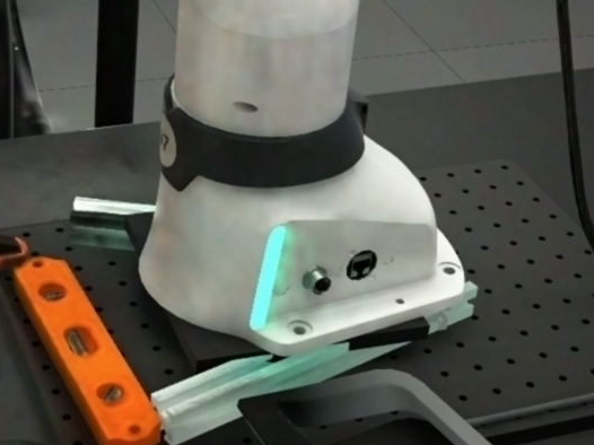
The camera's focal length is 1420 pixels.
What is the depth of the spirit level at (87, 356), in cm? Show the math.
True size ≈ 4.0 cm
Edge pixels: (59, 373), (113, 342)
Apparent size = √((113 − 59)² + (373 − 342)²) = 62 px
Distance = focal length × true size ÷ apparent size = 1420 × 4.0 ÷ 62 = 91.6 cm
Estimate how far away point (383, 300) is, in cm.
94.9
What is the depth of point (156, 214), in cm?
94.4
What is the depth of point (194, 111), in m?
0.869
